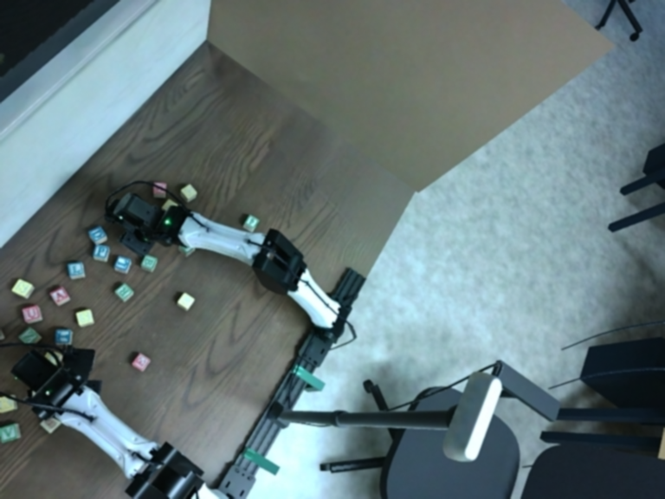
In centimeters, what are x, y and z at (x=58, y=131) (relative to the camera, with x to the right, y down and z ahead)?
(-58.8, -25.3, 108.0)

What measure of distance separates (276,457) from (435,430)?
65.3 centimetres

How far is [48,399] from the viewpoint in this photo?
2.763 ft

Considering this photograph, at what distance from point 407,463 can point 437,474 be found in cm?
11.8

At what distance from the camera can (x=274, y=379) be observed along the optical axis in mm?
1319

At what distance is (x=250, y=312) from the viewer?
1.348 m

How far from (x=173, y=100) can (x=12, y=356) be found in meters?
0.784

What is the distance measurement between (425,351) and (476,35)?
61.69 inches

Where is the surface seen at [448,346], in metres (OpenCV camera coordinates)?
(0.545, 0.460, 2.376)

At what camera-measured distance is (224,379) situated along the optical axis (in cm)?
127.6

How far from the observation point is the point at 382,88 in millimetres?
1332

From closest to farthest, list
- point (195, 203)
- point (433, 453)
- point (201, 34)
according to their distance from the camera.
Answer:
point (195, 203)
point (201, 34)
point (433, 453)

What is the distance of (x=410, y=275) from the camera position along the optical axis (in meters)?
2.417

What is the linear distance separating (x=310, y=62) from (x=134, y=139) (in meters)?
0.525

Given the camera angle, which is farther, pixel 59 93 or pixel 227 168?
pixel 227 168

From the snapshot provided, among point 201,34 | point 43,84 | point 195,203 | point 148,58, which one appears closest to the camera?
point 43,84

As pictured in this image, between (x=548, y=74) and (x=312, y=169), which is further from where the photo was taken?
(x=312, y=169)

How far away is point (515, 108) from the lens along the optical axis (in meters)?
1.175

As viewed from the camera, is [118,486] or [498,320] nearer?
[118,486]

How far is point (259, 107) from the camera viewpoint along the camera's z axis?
5.038 ft

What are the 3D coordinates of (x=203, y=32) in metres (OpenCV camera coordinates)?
(-0.380, -0.641, 1.487)

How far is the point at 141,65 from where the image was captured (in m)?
1.244

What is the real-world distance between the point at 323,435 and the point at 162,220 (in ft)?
4.358
